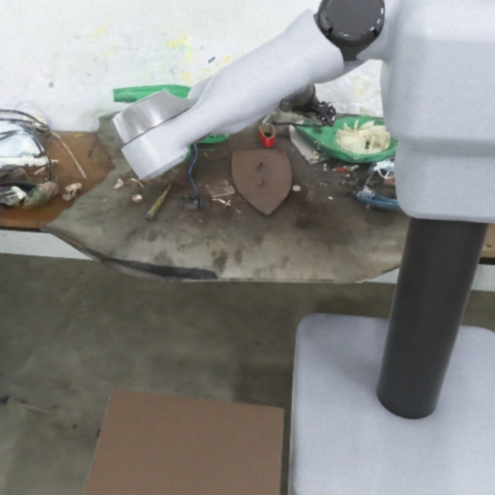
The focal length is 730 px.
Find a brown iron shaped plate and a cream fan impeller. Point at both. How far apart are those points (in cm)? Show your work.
Brown iron shaped plate: at (271, 177), depth ~ 174.0 cm
Cream fan impeller: at (351, 143), depth ~ 176.9 cm
Gap in the image plane ~ 21.5 cm
Depth gap = 176.9 - 174.0 = 2.9 cm
Straight-line distance = sqrt(gap in the image plane**2 + depth gap**2) = sqrt(21.5**2 + 2.9**2) = 21.7 cm
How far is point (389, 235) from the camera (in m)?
1.56
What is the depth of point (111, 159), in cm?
186.4
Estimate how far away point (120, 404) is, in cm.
150.5
